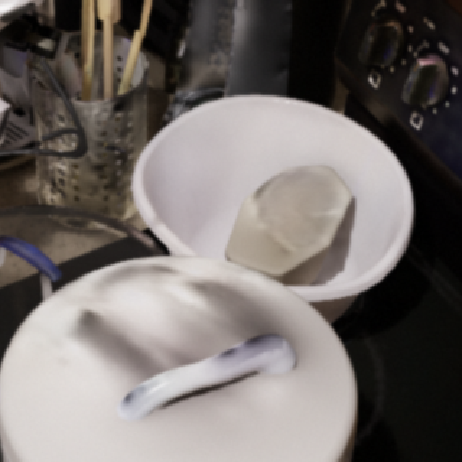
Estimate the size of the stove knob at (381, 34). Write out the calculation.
Real size ≈ 5.1 cm
Edge pixels: (381, 14), (381, 64)
Size in pixels = 64 - 14 = 50 px
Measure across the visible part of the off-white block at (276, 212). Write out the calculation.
Real size ≈ 10.0 cm
Edge pixels: (245, 198), (333, 238)
Size in pixels = √((333 - 245)² + (238 - 198)²) = 97 px
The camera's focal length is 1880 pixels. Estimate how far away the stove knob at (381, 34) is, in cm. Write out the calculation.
Distance from the camera = focal length × real size / size in pixels = 1880 × 5.1 / 50 = 191.8 cm
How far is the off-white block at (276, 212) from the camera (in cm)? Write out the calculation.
Distance from the camera = focal length × real size / size in pixels = 1880 × 10.0 / 97 = 193.8 cm
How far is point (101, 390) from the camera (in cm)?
147.1
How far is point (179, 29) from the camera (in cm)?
215.3
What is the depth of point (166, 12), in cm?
216.5
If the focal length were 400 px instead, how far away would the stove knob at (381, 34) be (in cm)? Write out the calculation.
Distance from the camera = focal length × real size / size in pixels = 400 × 5.1 / 50 = 40.8 cm
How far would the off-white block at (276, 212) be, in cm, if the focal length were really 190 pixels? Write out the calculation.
Distance from the camera = focal length × real size / size in pixels = 190 × 10.0 / 97 = 19.6 cm
